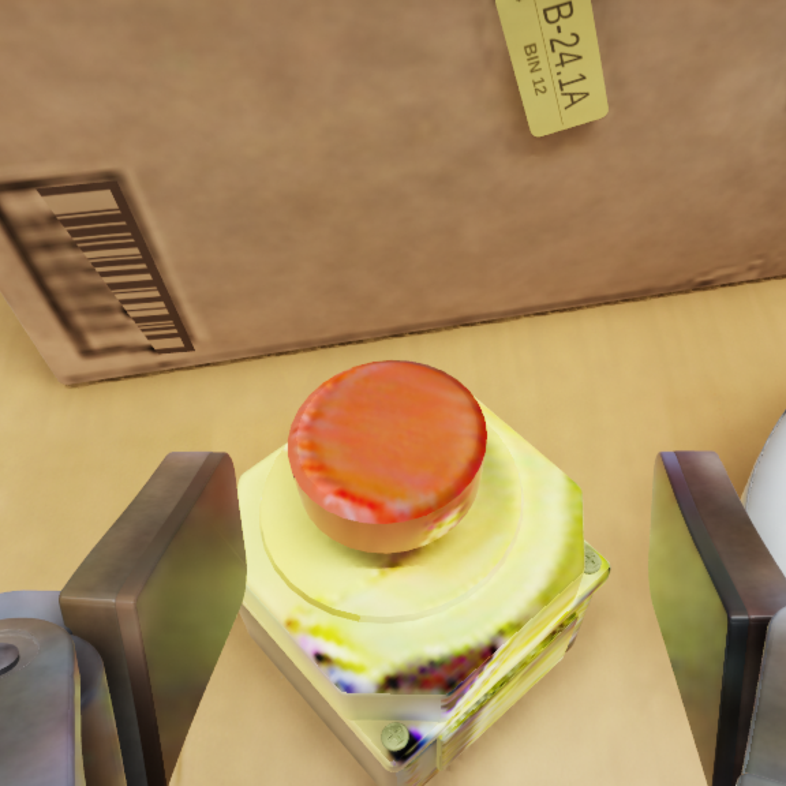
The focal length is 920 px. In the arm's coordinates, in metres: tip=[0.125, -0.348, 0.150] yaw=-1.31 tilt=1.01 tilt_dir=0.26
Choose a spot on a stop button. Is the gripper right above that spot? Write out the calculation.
Stop button: pixel (431, 576)
Spot straight below the gripper: (461, 681)
Offset right in the picture ≈ -0.007 m
Offset up in the picture ≈ 0.021 m
Picture right, in the arm's axes = (cos(yaw), sin(yaw)) = (cos(-1.31), sin(-1.31)) = (0.258, -0.966)
Picture up, in the arm's axes = (-sin(yaw), cos(yaw)) = (0.966, 0.258)
Move = offset right × picture right + offset up × picture up = -0.007 × (0.258, -0.966) + 0.021 × (0.966, 0.258) = (0.018, 0.012) m
Target = tip + move = (0.125, -0.348) + (0.018, 0.012) = (0.143, -0.336) m
Distance to move = √(0.018² + 0.012²) = 0.022 m
Lined up (within 0.02 m)? 0.022 ≥ 0.02, so no
